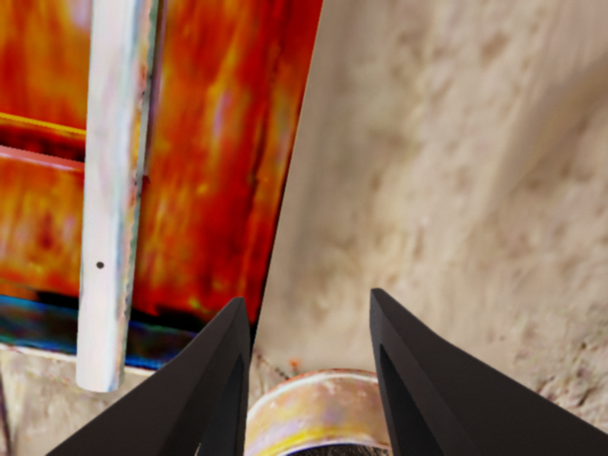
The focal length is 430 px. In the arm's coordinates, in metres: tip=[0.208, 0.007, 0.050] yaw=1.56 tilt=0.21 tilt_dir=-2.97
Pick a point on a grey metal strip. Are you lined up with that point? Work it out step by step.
Grey metal strip: pixel (106, 302)
Spot straight below the gripper: (310, 224)
Offset right in the image ≈ -0.077 m
Offset up in the image ≈ -0.013 m
Image right, in the arm's axes = (cos(yaw), sin(yaw)) = (cos(1.56), sin(1.56)) = (0.011, 1.000)
Image up, in the arm's axes = (-sin(yaw), cos(yaw)) = (-1.000, 0.011)
Move = offset right × image right + offset up × image up = -0.077 × (0.011, 1.000) + (-0.013) × (-1.000, 0.011) = (0.012, -0.077) m
New position = tip + move = (0.208, 0.007) + (0.012, -0.077) = (0.220, -0.070) m
Distance to move = √(0.012² + (-0.077)²) = 0.078 m
Lined up (within 0.02 m)? 0.078 ≥ 0.02, so no
